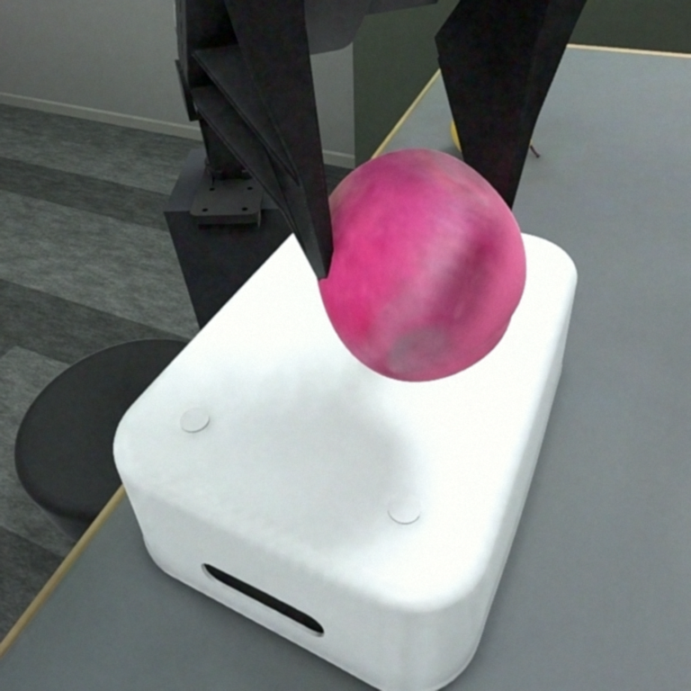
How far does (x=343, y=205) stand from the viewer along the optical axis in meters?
0.17

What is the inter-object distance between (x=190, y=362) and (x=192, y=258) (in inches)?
13.95

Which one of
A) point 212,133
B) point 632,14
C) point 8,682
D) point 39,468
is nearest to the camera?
point 8,682

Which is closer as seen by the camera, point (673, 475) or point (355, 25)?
point (355, 25)

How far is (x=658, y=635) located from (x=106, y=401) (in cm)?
107.2

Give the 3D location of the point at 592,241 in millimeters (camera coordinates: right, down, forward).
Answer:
(230, -97, 510)

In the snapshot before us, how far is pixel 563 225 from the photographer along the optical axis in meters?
0.53

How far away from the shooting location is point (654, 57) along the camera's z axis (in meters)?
0.83

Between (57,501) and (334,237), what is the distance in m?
1.00

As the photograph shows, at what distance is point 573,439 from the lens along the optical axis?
1.178 feet

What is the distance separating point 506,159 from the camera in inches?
7.25

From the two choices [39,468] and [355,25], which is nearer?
[355,25]

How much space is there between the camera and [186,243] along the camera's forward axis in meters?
0.60

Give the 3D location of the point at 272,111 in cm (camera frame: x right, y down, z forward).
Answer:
(-1.9, -6.0, 14.0)

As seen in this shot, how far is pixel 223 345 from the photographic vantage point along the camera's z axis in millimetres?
299

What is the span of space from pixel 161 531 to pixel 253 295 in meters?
0.14

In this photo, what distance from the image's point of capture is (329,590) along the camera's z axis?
8.66 inches
